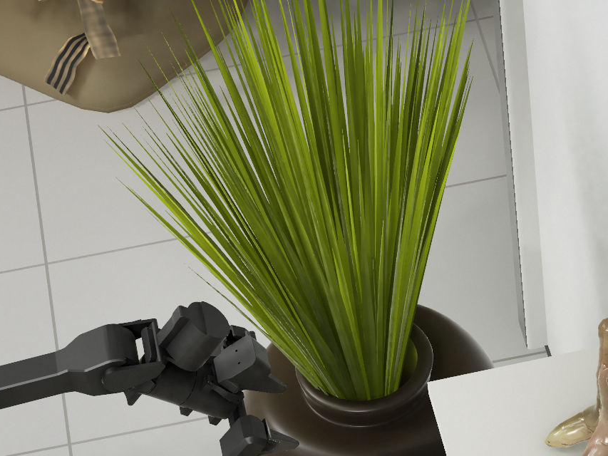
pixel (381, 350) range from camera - 3.7 m
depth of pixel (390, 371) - 3.8 m
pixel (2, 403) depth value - 3.2 m
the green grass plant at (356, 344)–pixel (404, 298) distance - 0.1 m
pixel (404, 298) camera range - 3.7 m
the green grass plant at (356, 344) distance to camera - 3.7 m
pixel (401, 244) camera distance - 3.6 m
